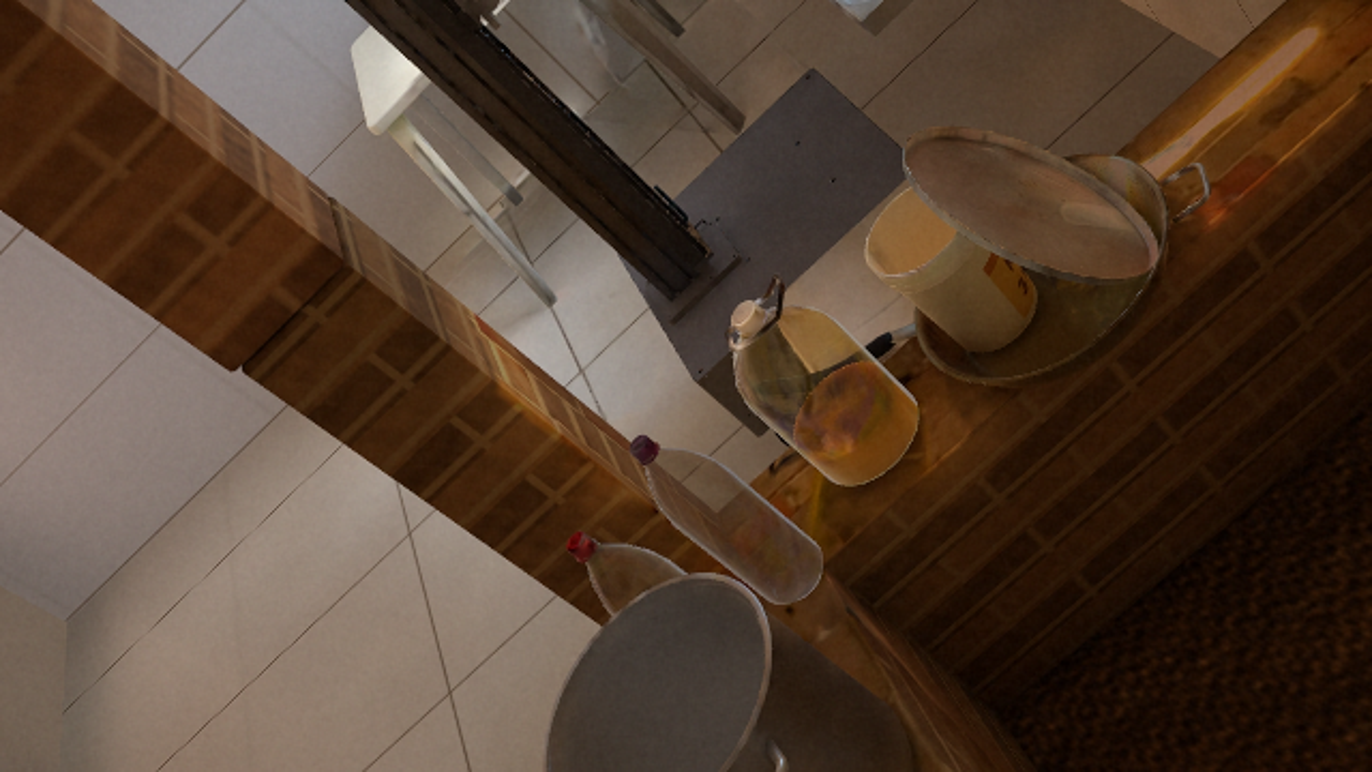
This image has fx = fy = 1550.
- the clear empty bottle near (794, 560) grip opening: 0.1 m
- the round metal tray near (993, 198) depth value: 2.0 m
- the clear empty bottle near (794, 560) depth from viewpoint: 2.0 m
